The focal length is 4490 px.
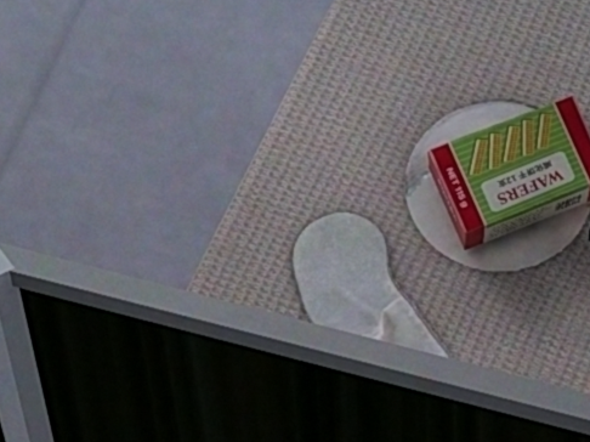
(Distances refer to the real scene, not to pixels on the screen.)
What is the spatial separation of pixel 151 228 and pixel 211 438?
168.7 cm

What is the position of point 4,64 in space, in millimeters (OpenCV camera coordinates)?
(-352, -189, 5435)

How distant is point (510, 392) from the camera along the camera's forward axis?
132.80 inches

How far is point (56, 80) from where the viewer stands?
213.55 inches

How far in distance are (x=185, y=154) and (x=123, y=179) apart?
0.080 metres

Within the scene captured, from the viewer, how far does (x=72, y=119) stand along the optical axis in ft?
17.726

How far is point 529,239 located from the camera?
4.529 m

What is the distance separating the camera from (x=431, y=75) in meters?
4.615

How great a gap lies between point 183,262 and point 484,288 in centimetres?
86.7

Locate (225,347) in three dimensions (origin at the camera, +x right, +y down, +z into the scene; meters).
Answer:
(-0.054, 0.098, 3.469)

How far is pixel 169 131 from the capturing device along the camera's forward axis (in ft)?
17.691

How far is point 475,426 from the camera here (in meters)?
3.460

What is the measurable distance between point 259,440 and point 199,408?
61mm

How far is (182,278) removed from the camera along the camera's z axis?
17.440 ft

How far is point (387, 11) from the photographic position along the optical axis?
4.645m

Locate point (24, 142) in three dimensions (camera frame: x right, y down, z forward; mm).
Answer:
(-324, -94, 5393)
